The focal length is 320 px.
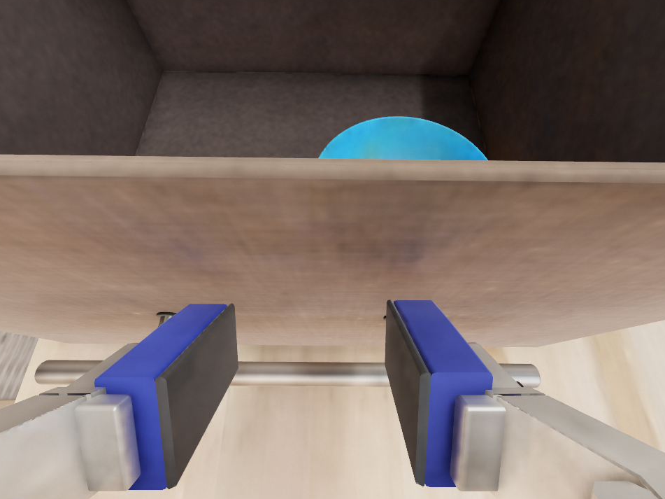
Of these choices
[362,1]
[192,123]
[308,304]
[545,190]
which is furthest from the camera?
[192,123]

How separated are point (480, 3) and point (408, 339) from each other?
0.334 meters

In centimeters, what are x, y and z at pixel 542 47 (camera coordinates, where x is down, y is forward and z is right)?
(-13.6, 21.8, 14.2)

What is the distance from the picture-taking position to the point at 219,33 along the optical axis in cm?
30.5

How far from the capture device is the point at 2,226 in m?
0.065

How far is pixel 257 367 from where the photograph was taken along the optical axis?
126 millimetres

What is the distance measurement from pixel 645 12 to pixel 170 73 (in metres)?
0.375

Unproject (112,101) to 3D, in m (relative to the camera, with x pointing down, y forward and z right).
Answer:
(-0.119, 0.265, -0.177)

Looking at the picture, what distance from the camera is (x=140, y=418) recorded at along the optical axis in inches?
2.03

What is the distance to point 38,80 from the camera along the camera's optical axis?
200mm

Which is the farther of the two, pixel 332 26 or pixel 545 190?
pixel 332 26

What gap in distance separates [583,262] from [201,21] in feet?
1.151

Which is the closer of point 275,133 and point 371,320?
point 371,320

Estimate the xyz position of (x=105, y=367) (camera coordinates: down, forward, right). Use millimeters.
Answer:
(20, 56, -39)

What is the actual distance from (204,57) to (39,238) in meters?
0.327

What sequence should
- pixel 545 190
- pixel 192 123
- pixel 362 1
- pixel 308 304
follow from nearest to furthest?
pixel 545 190, pixel 308 304, pixel 362 1, pixel 192 123

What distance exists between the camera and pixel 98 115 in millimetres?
250

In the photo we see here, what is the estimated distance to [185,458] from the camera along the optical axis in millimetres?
57

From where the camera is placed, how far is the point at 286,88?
332 mm

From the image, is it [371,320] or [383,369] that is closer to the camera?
[383,369]

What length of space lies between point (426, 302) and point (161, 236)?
6.2 centimetres

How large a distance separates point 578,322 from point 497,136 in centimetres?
18.8

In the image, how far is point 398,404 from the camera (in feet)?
0.217
